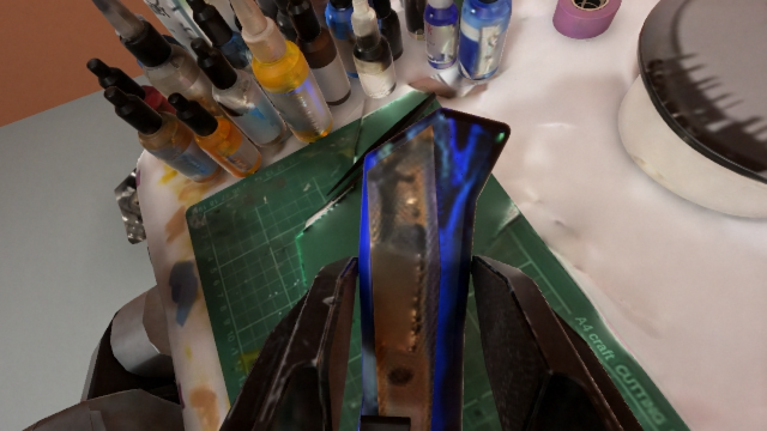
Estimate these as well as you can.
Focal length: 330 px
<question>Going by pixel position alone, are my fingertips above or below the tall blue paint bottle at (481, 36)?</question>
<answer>The fingertips appear below the tall blue paint bottle at (481, 36) in the image.</answer>
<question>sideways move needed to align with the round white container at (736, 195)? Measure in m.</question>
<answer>From here, 0.179m right.</answer>
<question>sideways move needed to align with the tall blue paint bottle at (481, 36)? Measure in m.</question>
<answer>From here, 0.051m right.</answer>
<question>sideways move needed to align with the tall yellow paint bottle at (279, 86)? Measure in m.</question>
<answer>From here, 0.082m left.</answer>
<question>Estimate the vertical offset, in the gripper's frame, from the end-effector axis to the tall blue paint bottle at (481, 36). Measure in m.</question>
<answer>Move the gripper 0.071m up.</answer>
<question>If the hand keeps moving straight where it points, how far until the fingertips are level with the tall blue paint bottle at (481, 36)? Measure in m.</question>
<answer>0.169m in the pointing direction.</answer>
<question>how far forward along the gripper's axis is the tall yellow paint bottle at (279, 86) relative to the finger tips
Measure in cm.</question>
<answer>Close to 13.4cm.</answer>
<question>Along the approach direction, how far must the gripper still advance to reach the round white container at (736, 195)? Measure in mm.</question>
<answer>80mm forward.</answer>
